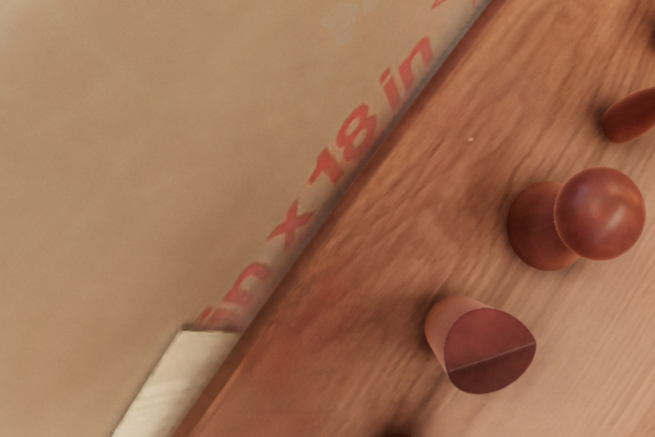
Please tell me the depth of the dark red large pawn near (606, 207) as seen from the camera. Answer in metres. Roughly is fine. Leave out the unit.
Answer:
0.15
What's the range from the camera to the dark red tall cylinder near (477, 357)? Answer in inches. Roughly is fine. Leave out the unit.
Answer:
6
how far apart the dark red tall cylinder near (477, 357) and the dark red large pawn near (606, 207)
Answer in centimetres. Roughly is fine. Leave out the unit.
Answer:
6
